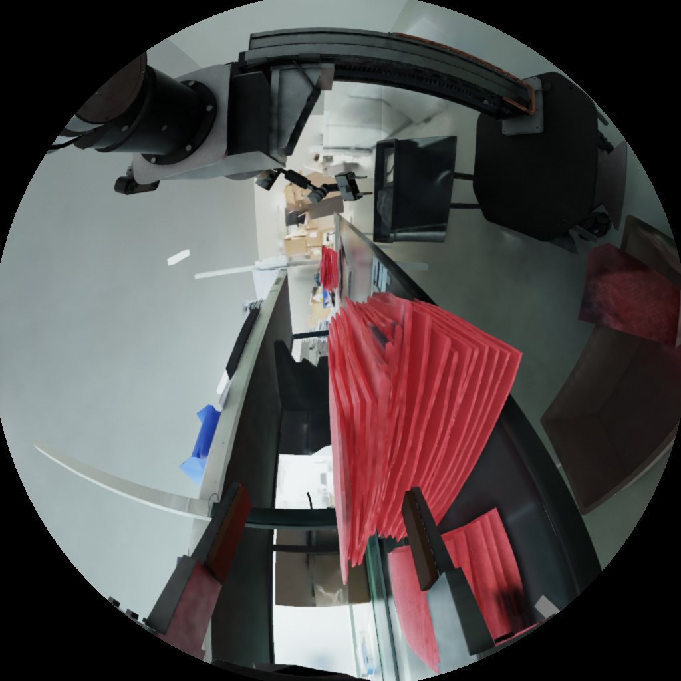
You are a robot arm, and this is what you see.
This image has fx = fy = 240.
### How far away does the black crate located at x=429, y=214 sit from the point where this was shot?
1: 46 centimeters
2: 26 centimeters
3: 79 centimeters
3: 79 centimeters

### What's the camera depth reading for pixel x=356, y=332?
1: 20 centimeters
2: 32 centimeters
1: 20 centimeters

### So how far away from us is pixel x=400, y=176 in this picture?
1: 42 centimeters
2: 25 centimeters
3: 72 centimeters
3: 72 centimeters

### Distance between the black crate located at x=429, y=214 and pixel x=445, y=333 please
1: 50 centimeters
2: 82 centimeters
2: 82 centimeters

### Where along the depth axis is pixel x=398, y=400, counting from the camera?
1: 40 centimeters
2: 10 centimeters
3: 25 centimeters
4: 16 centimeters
4: 16 centimeters

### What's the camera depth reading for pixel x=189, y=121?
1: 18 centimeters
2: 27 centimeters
1: 18 centimeters

